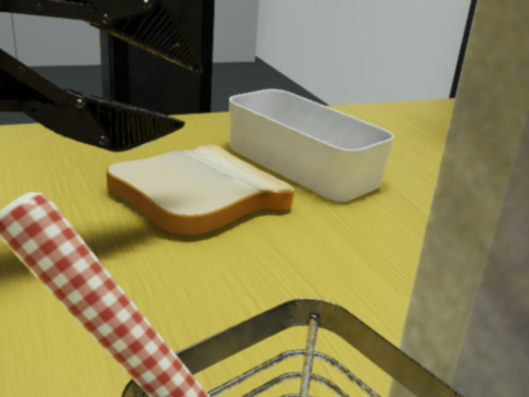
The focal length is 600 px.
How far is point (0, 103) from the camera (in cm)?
30.5
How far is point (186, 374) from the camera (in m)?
0.147
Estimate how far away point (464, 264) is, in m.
0.181
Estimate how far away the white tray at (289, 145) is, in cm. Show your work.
True span ≈ 14.8 cm
Opposite edges: (229, 114), (384, 174)
Span in pixels = √((384 − 229)² + (174 − 114)²) = 166 px
Depth = focal length × true span ÷ span in pixels = 600 × 14.8 ÷ 166 = 53.5 cm
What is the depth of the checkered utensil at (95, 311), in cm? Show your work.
True span ≈ 1.2 cm
Opposite edges: (80, 324), (122, 290)
Span in pixels = √((122 − 80)² + (324 − 290)²) = 54 px
Depth = focal length × true span ÷ span in pixels = 600 × 1.2 ÷ 54 = 13.3 cm
